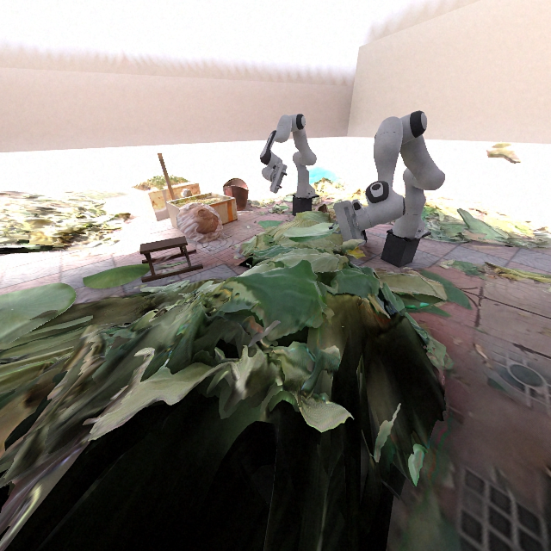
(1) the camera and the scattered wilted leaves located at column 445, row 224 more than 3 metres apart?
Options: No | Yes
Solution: No
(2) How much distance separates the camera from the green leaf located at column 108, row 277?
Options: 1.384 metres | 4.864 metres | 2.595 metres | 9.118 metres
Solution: 1.384 metres
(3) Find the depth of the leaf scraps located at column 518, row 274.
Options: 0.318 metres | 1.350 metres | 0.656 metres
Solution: 1.350 metres
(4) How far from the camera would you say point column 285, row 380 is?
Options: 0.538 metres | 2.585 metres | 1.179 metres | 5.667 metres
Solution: 0.538 metres
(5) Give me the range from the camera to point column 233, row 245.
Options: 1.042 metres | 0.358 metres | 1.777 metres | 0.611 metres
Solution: 1.777 metres
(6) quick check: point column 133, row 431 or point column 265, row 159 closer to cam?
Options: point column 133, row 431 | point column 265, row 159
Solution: point column 133, row 431
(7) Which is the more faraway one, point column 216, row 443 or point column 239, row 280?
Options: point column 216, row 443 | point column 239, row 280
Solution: point column 239, row 280
